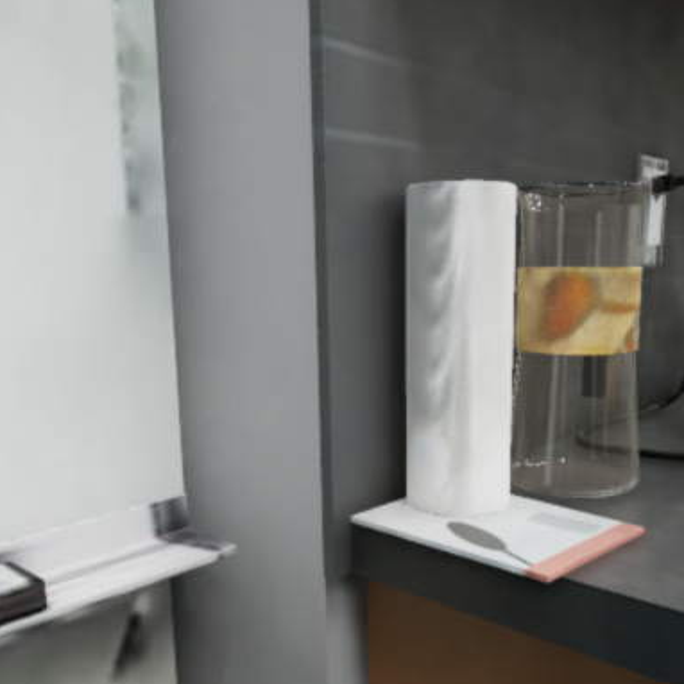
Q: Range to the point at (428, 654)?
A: The depth is 47.1 cm.
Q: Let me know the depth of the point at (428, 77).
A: 52.0 cm.
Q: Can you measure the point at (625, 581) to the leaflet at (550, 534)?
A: ~6.3 cm
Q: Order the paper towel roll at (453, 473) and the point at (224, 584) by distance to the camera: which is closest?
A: Should be the paper towel roll at (453, 473).
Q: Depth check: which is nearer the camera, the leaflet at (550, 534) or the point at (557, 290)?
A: Pretty sure it's the leaflet at (550, 534).
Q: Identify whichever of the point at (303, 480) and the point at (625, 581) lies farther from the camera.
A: The point at (303, 480), by depth.
